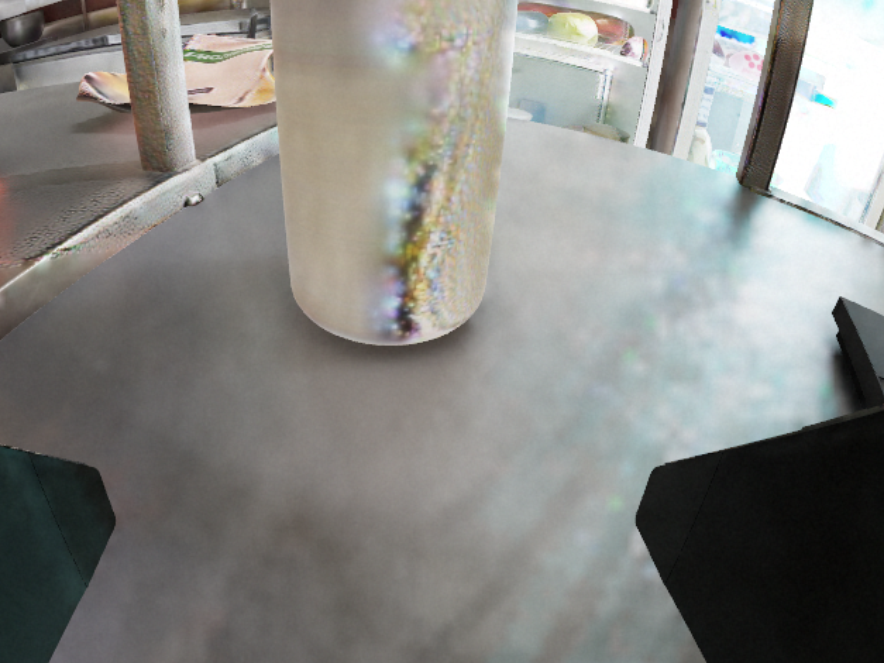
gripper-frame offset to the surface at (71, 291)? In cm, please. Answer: 13 centimetres to the left / 2 centimetres down / 15 centimetres forward
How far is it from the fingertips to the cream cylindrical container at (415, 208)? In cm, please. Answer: 9 centimetres
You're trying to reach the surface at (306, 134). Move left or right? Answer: left
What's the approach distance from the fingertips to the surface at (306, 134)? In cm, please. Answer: 9 centimetres
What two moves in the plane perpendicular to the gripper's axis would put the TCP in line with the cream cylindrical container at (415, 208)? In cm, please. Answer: 1 centimetre to the right; 2 centimetres up
